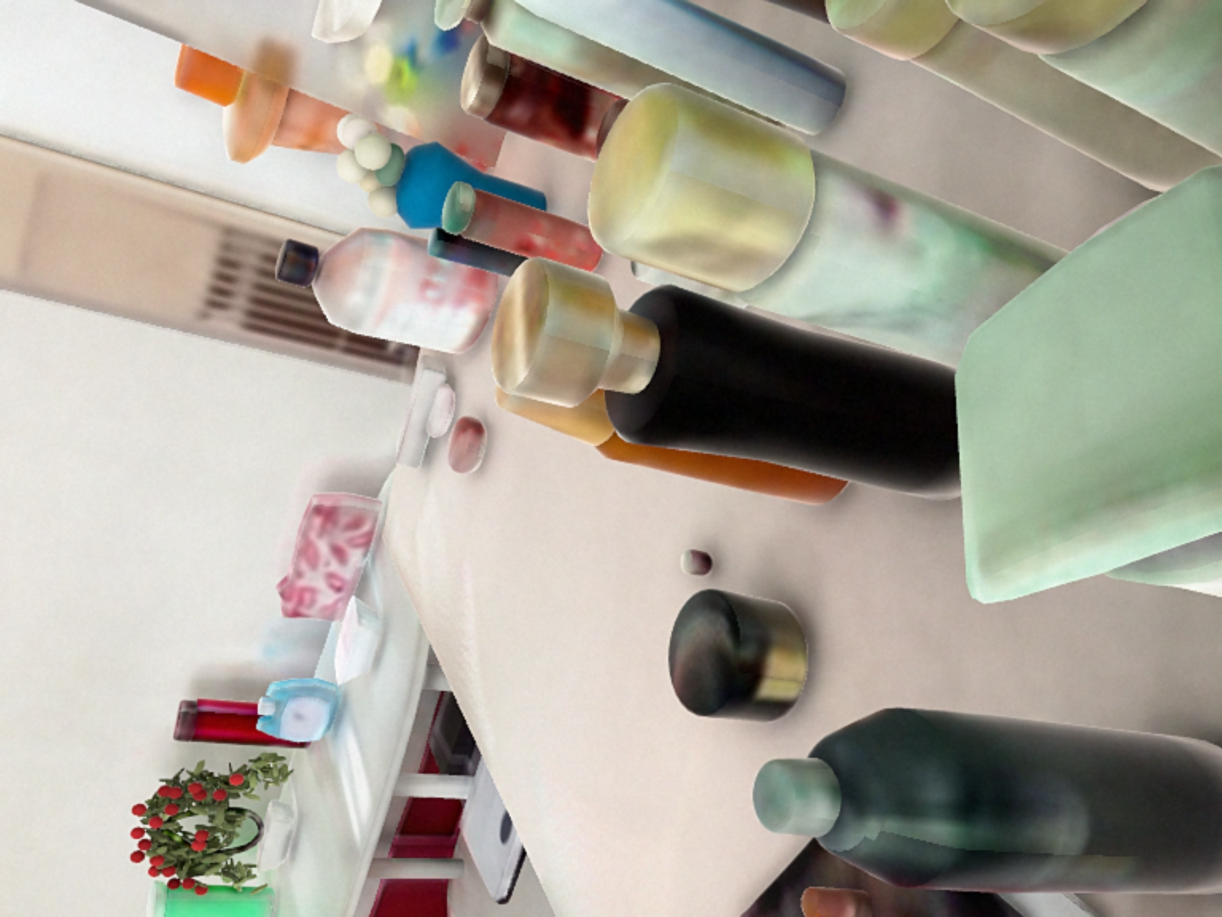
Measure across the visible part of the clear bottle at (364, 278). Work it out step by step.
True span ≈ 15.7 cm
Edges: (278, 257), (491, 311)
Span in pixels = sqrt((491 - 278)^2 + (311 - 257)^2) = 220 px
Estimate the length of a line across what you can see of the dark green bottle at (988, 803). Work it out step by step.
True span ≈ 3.5 cm
Edges: (983, 891), (995, 714)
Span in pixels = sqrt((995 - 983)^2 + (891 - 714)^2) = 177 px
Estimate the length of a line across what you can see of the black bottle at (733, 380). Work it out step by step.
True span ≈ 4.3 cm
Edges: (718, 455), (748, 310)
Span in pixels = sqrt((748 - 718)^2 + (455 - 310)^2) = 148 px
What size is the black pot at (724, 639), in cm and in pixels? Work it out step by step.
True span ≈ 5.7 cm
Edges: (668, 648), (808, 663)
Span in pixels = sqrt((808 - 668)^2 + (663 - 648)^2) = 141 px
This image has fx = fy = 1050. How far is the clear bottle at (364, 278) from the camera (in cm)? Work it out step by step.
Depth = focal length * true span / span in pixels = 1050 * 15.7 / 220 = 74.9 cm
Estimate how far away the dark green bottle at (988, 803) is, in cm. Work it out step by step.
Depth = focal length * true span / span in pixels = 1050 * 3.5 / 177 = 20.8 cm
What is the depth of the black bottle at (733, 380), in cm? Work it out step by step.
Depth = focal length * true span / span in pixels = 1050 * 4.3 / 148 = 30.5 cm
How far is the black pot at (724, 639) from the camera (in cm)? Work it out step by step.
Depth = focal length * true span / span in pixels = 1050 * 5.7 / 141 = 42.4 cm
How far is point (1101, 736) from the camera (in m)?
0.235
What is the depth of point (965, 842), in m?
0.200
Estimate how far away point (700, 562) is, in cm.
46.7
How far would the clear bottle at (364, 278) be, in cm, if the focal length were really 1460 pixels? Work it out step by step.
Depth = focal length * true span / span in pixels = 1460 * 15.7 / 220 = 104.2 cm
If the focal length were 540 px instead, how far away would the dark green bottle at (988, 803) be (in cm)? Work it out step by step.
Depth = focal length * true span / span in pixels = 540 * 3.5 / 177 = 10.7 cm
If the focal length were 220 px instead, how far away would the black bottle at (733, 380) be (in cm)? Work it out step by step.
Depth = focal length * true span / span in pixels = 220 * 4.3 / 148 = 6.4 cm
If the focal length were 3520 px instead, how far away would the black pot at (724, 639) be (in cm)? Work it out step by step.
Depth = focal length * true span / span in pixels = 3520 * 5.7 / 141 = 142.3 cm
